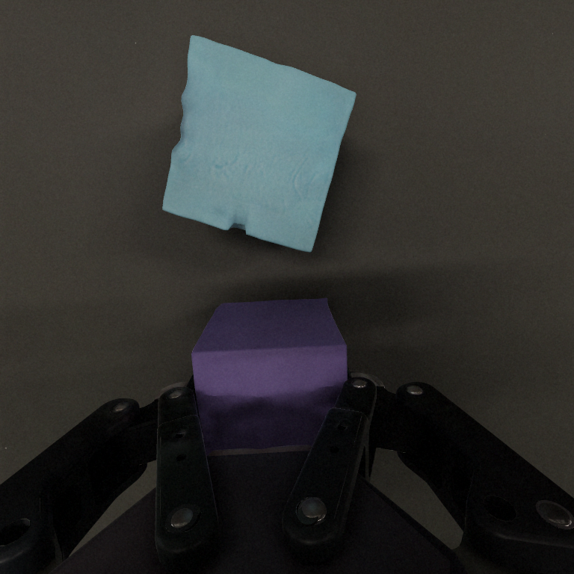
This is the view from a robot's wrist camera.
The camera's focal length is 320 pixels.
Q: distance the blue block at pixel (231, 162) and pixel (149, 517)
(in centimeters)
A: 10.7 centimeters.
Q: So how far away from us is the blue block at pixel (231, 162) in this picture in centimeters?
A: 11.5 centimeters.
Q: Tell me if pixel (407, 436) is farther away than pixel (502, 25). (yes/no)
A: No.
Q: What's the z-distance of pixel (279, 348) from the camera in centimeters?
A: 11.5 centimeters.
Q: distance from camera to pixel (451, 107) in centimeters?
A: 16.3 centimeters.
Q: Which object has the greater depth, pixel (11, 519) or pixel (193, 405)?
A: Pixel (193, 405).
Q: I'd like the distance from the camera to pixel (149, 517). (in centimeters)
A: 7.1 centimeters.
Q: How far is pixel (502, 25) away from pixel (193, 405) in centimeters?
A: 22.3 centimeters.
